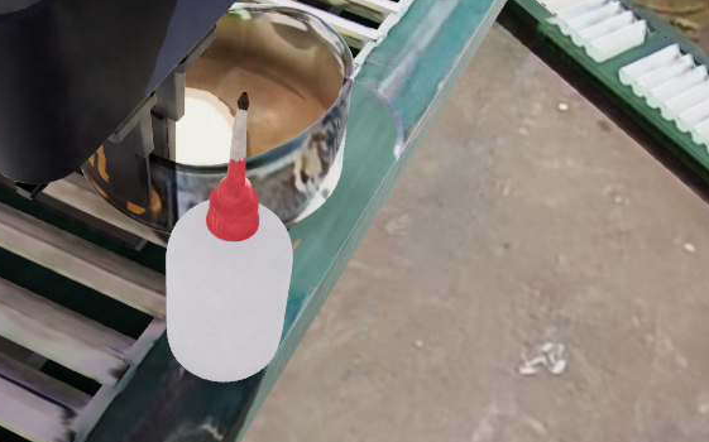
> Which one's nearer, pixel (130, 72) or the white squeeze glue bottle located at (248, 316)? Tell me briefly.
Should be pixel (130, 72).
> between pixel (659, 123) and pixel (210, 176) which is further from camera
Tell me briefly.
That's pixel (659, 123).
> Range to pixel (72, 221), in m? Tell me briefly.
I'd estimate 0.533 meters.
